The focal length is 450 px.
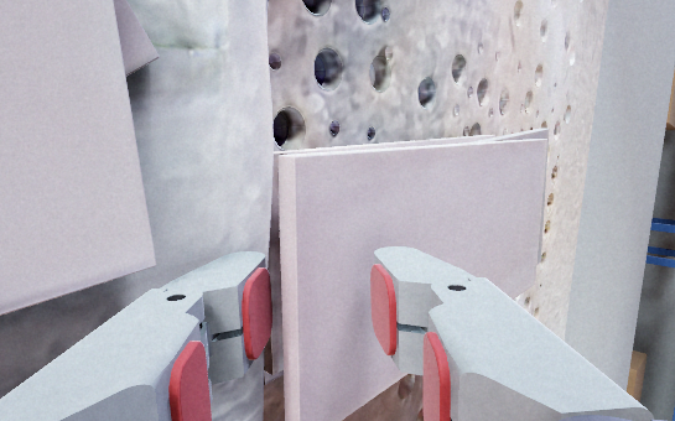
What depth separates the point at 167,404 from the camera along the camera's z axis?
0.104 metres

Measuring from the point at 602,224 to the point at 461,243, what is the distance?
84.0cm

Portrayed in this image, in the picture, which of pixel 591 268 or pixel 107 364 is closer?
pixel 107 364

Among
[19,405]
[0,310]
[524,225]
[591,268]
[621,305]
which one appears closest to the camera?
[19,405]

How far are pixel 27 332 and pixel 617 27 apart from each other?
1013 mm

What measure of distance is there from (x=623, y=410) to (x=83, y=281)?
0.140 m

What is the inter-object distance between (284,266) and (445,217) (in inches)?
4.47

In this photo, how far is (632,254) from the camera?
1.271 metres

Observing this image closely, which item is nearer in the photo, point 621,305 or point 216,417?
point 216,417

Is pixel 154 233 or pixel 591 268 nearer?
pixel 154 233

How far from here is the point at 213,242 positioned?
7.58 inches

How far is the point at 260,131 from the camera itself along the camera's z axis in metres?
0.211

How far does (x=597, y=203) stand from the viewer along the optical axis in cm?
90.5

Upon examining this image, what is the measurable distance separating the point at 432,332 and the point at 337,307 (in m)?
0.081

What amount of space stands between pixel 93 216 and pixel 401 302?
0.102 metres

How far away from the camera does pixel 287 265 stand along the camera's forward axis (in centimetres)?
17.7

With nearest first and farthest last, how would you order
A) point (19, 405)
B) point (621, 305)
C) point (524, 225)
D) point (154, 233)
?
point (19, 405), point (154, 233), point (524, 225), point (621, 305)

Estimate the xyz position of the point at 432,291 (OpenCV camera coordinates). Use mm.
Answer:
(30, 25, 141)

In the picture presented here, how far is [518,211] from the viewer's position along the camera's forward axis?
13.24 inches

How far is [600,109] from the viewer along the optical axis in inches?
32.72

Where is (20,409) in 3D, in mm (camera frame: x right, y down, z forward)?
(-61, 38, 87)

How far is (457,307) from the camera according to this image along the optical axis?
0.127 metres

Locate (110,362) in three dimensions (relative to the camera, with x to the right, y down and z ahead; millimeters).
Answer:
(-52, 35, 103)
